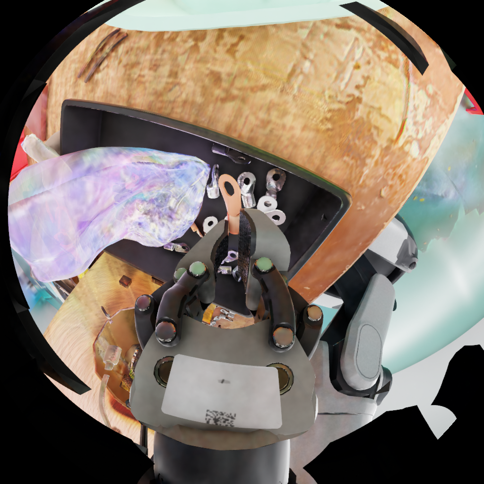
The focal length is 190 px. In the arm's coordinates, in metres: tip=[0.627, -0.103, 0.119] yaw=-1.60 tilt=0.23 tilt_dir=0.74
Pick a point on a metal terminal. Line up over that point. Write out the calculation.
Metal terminal: pixel (275, 186)
Where the gripper would land: (252, 176)
Offset right in the image ≈ 0.028 m
Offset up in the image ≈ -0.010 m
Image right, in the arm's axes = (cos(yaw), sin(yaw)) = (cos(-1.60), sin(-1.60)) = (-0.029, -1.000)
Image up, in the arm's axes = (-sin(yaw), cos(yaw)) = (1.000, -0.029)
Move = offset right × image right + offset up × image up = 0.028 × (-0.029, -1.000) + (-0.010) × (1.000, -0.029) = (-0.011, -0.028) m
New position = tip + move = (0.627, -0.103) + (-0.011, -0.028) = (0.616, -0.131) m
Length of the move = √((-0.011)² + (-0.028)²) = 0.030 m
Lined up to begin with (within 0.02 m)? 0.030 ≥ 0.02, so no
